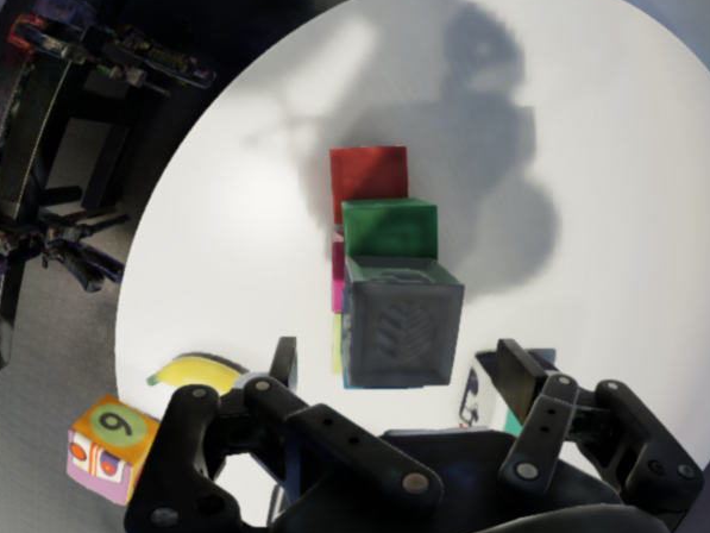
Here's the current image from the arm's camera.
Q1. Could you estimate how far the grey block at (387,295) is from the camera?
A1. 18.2 centimeters.

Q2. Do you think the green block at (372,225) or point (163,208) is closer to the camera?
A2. The green block at (372,225).

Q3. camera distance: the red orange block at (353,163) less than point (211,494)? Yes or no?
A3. No.

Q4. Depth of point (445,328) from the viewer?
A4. 18.8 centimeters.

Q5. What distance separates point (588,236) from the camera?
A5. 34.9 centimeters.

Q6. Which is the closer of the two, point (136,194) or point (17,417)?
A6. Point (136,194).

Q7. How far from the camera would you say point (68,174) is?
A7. 96.9 centimeters.

